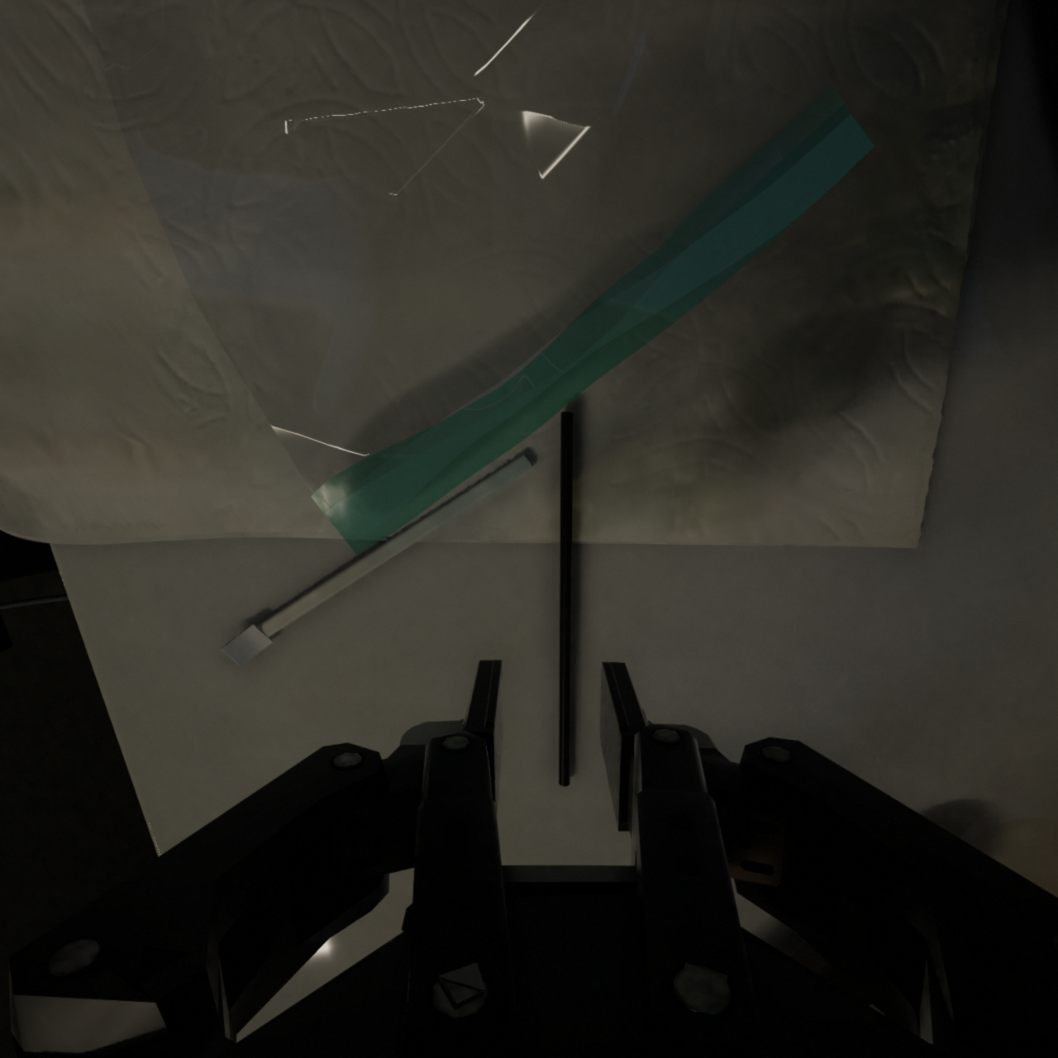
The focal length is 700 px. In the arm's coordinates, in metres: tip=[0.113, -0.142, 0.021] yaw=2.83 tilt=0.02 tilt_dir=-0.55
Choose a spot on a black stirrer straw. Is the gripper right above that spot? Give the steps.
Black stirrer straw: at (563, 771)
Going straight down, the gripper lands at: (549, 635)
Offset right in the image ≈ 0.005 m
Offset up in the image ≈ -0.044 m
Image right, in the arm's axes = (cos(yaw), sin(yaw)) = (cos(2.83), sin(2.83)) = (-0.952, 0.307)
Image up, in the arm's axes = (-sin(yaw), cos(yaw)) = (-0.307, -0.952)
Move = offset right × image right + offset up × image up = 0.005 × (-0.952, 0.307) + (-0.044) × (-0.307, -0.952) = (0.009, 0.043) m
New position = tip + move = (0.113, -0.142) + (0.009, 0.043) = (0.122, -0.099) m
Distance to move = √(0.009² + 0.043²) = 0.044 m
Lined up (within 0.02 m)? 0.044 ≥ 0.02, so no
